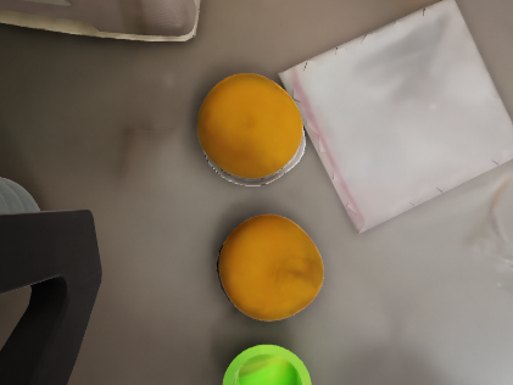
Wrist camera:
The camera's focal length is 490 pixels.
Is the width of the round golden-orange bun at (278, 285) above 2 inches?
yep

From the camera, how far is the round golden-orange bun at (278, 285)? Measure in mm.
It's about 393 millimetres away.

